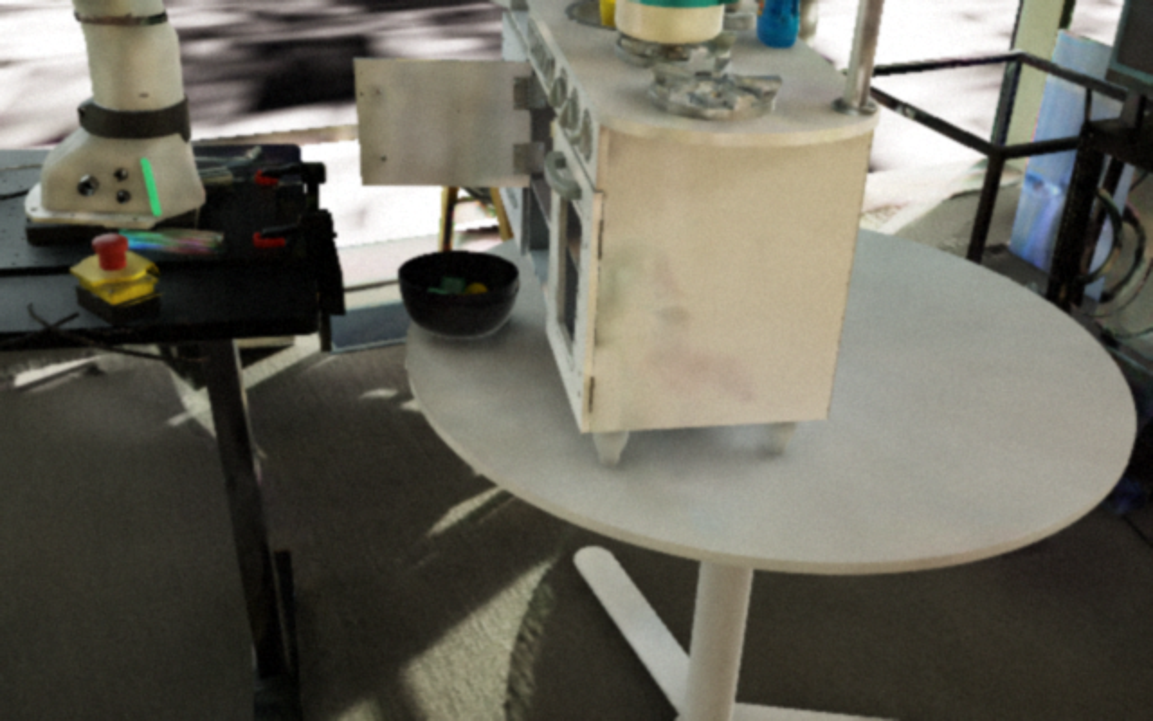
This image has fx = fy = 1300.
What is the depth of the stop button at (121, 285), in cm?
148.8
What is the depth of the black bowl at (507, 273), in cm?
182.0
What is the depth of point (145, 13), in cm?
153.5
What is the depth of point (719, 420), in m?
1.505
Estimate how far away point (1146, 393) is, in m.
2.814
